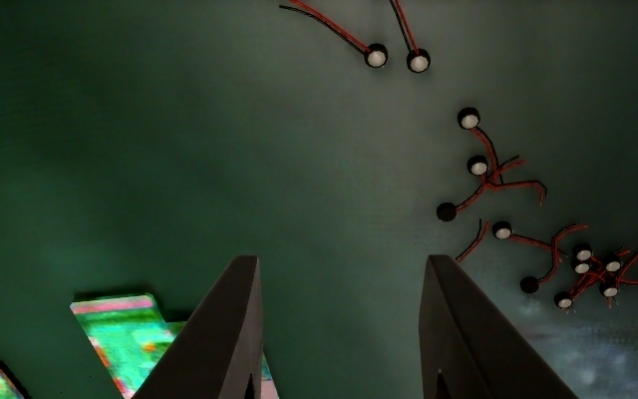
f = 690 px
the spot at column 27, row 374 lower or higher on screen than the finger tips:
lower
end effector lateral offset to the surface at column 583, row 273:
right 5.5 cm
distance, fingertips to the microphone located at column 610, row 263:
7.8 cm
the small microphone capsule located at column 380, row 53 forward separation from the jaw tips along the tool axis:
3.8 cm
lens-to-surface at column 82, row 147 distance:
12.9 cm
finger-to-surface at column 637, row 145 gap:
7.0 cm
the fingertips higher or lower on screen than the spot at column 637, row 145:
lower
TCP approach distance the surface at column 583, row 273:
4.2 cm
